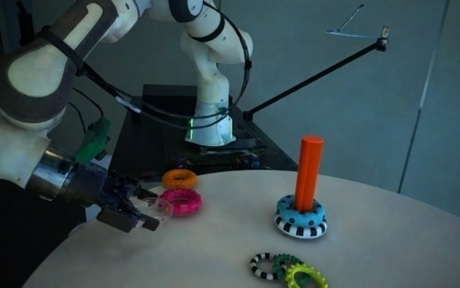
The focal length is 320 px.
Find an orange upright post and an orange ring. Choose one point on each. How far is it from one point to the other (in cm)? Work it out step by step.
Orange upright post: at (306, 160), depth ≈ 60.2 cm
Orange ring: at (167, 176), depth ≈ 80.3 cm
Gap in the image plane ≈ 30.6 cm
Depth gap = 80.3 − 60.2 = 20.1 cm
Distance = √(gap in the image plane² + depth gap²) = √(30.6² + 20.1²) = 36.6 cm
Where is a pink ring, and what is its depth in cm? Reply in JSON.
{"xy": [192, 207], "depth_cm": 67.7}
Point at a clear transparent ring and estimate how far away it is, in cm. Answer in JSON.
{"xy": [146, 201], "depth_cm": 62.7}
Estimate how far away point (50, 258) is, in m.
0.536
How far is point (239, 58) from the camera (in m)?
1.007
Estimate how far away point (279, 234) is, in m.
0.638
